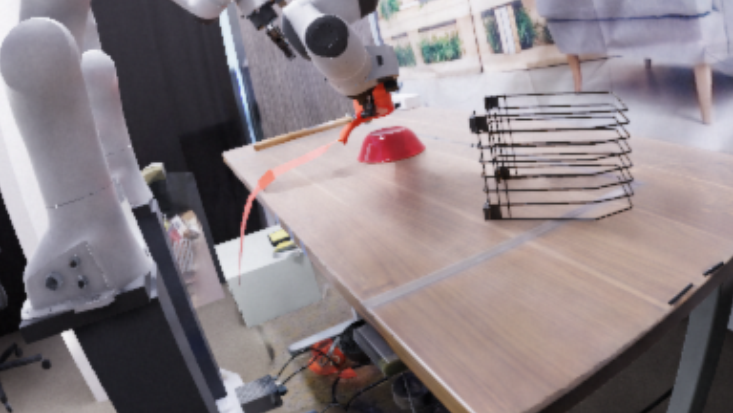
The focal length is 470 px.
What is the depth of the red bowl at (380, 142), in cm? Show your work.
Physical size ≈ 13.8 cm
Opposite edges: (360, 150), (419, 138)
Size in the image = √((419 − 360)² + (150 − 138)²) = 60 px
Depth = focal length × physical size / size in the image = 470 × 13.8 / 60 = 108.1 cm
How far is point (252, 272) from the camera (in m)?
2.108
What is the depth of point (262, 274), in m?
2.127
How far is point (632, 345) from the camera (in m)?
0.338
